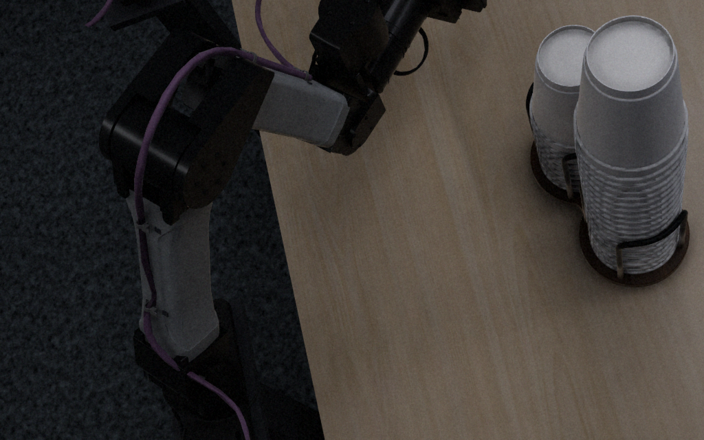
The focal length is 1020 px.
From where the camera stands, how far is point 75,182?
213.0 cm

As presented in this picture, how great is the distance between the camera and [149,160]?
2.606ft

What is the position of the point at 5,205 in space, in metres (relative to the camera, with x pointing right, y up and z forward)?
(-0.730, 0.031, 2.157)

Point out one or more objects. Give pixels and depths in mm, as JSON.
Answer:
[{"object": "double cup holder", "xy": [574, 199], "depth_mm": 1083}, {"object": "white paper cup", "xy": [633, 53], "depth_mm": 709}]

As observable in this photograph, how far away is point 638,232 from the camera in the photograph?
3.011 feet

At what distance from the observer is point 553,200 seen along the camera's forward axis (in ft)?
3.609

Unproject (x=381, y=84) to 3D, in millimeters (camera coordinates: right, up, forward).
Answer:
(29, 137, 1030)

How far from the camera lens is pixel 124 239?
2055 millimetres

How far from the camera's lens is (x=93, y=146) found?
2147 millimetres

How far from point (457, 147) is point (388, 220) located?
11.3 cm

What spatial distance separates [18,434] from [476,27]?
50.50 inches

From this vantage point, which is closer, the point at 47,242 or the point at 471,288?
the point at 471,288

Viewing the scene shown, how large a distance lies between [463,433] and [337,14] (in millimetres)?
438

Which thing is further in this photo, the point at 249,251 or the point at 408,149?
the point at 249,251

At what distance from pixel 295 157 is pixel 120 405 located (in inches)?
36.74

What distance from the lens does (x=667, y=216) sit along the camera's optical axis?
91.6 centimetres

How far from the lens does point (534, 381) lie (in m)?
1.044

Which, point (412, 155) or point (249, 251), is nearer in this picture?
point (412, 155)
